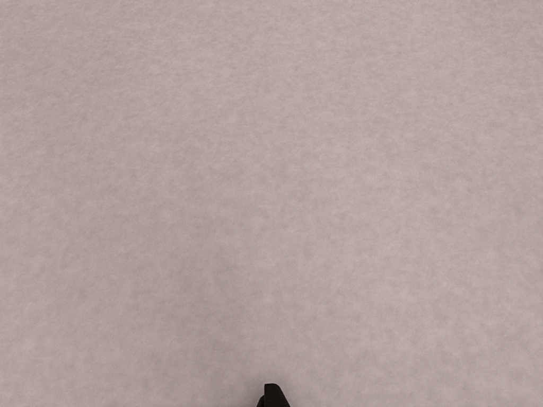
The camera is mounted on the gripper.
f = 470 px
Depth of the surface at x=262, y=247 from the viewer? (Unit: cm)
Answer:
~13.6 centimetres
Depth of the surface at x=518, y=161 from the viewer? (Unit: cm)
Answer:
~14.8 centimetres
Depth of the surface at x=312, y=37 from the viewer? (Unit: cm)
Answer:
~18.1 centimetres
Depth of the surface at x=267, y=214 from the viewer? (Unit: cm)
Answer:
~14.1 centimetres
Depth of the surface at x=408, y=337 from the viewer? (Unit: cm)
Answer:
~12.2 centimetres
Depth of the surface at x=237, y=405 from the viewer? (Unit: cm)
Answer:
~11.5 centimetres
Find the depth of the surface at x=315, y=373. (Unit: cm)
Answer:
~11.8 centimetres
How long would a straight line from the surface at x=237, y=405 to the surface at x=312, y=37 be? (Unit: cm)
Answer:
~13.4 centimetres
